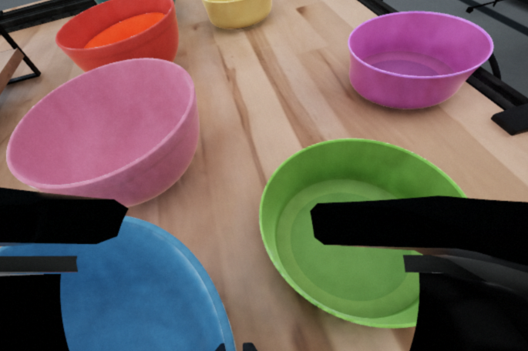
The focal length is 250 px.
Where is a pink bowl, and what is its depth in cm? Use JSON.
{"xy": [151, 135], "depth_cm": 27.2}
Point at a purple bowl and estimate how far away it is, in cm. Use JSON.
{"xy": [391, 46], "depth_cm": 29.1}
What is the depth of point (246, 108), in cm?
28.8
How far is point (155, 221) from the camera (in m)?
0.22
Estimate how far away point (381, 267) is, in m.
0.17
